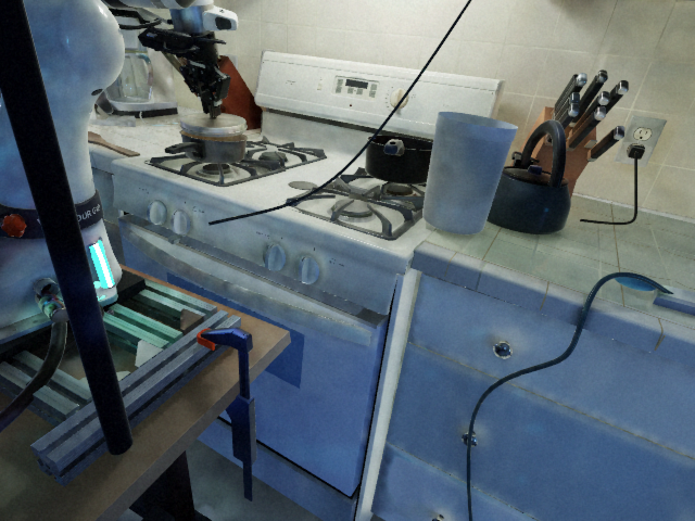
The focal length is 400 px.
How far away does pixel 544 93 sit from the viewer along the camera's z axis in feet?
3.420

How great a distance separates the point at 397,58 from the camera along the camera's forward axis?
118.2cm

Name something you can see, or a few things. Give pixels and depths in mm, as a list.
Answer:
- stove knob (158,215): 893 mm
- dark kettle (523,200): 777 mm
- burner grate (377,198): 936 mm
- silver pot lid (193,121): 941 mm
- broiler drawer (293,475): 1029 mm
- translucent plastic container (459,154): 685 mm

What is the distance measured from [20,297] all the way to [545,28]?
1.195m

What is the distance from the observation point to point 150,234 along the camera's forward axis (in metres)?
0.957

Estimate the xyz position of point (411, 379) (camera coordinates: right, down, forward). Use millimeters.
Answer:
(132, 247, 832)

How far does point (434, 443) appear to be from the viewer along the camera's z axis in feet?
2.855

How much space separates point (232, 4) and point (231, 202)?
95.8 centimetres

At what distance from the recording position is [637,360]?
1.972 ft

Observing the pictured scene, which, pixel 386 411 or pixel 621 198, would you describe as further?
pixel 621 198

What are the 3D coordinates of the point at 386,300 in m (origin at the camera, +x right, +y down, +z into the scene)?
(0.066, 0.068, 0.689)

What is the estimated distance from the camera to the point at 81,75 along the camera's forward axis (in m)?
0.433

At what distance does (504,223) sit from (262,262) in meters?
0.492

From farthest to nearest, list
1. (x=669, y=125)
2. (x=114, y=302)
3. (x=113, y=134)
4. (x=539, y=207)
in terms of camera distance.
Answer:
(x=113, y=134) > (x=669, y=125) > (x=539, y=207) > (x=114, y=302)

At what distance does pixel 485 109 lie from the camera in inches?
40.05

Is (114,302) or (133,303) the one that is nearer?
(114,302)

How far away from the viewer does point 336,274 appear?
726 millimetres

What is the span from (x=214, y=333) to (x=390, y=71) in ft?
2.979
